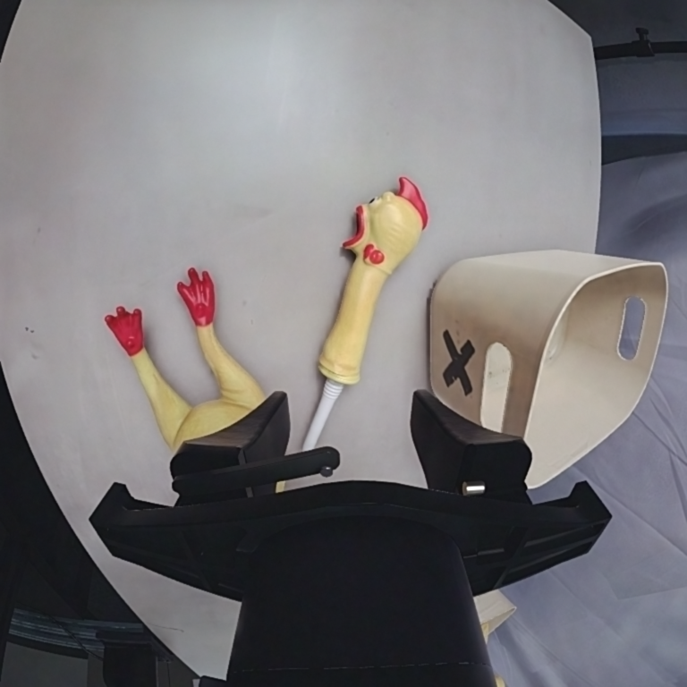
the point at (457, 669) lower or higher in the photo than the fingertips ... Lower.
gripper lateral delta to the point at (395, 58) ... Right: 4.2 cm.
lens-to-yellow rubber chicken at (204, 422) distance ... 21.9 cm.
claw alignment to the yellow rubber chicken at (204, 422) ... Left: 10.2 cm; down: 4.1 cm.
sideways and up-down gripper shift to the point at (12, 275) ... Left: 26.8 cm; up: 7.9 cm.
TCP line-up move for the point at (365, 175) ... Right: 1.4 cm; up: 12.8 cm.
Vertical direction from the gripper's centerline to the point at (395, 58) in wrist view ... Up.
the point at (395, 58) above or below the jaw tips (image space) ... Above.
